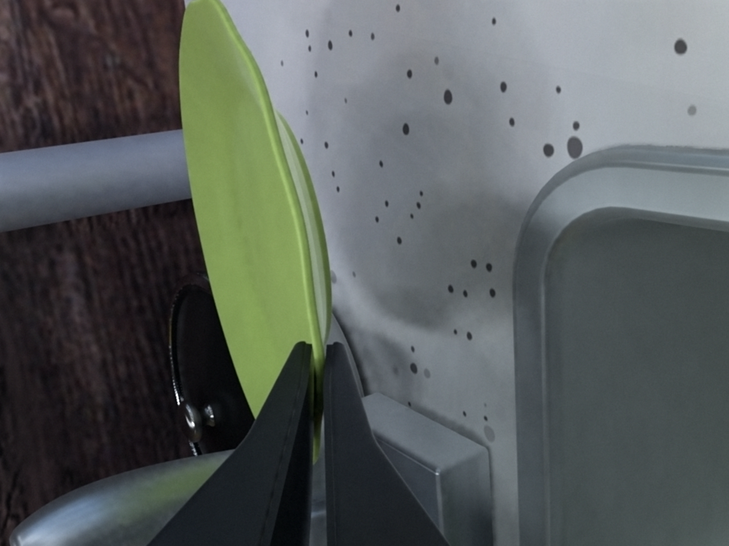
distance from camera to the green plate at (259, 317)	7.7 inches
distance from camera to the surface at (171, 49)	12.4 inches
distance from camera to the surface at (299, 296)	6.2 inches
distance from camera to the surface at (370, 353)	9.9 inches
